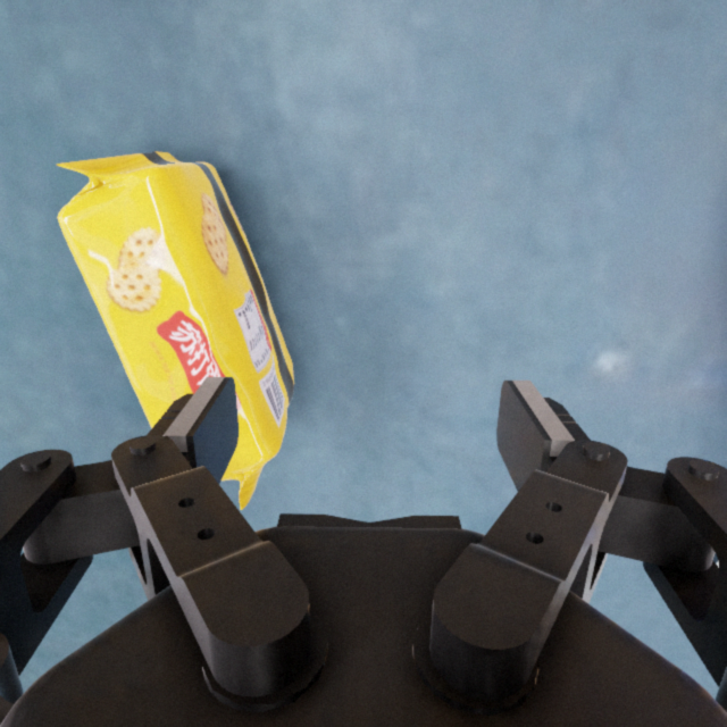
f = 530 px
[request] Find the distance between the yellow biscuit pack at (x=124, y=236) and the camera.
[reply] 19.3 cm
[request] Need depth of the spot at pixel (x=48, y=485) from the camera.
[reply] 9.6 cm
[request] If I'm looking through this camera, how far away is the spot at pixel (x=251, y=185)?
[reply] 27.3 cm
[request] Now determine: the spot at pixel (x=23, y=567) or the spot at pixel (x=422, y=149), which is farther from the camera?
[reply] The spot at pixel (x=422, y=149)
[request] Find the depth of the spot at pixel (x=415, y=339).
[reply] 29.8 cm
